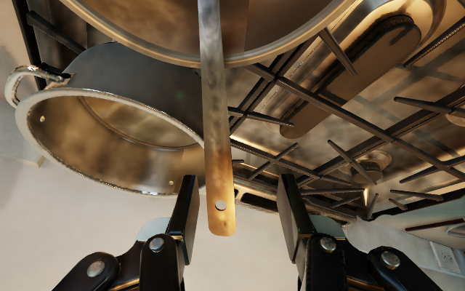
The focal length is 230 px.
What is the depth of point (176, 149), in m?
0.400
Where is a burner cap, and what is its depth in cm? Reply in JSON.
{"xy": [378, 49], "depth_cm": 26.5}
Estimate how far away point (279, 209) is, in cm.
11.9
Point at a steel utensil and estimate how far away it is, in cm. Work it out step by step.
Location: (222, 174)
Opposite edges: (202, 118), (228, 117)
Span in the image = √((228 − 202)² + (118 − 117)²) = 26 px
Physical span ≈ 1.6 cm
Depth = focal length × physical span / span in the image = 230 × 1.6 / 26 = 14.2 cm
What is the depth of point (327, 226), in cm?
9.1
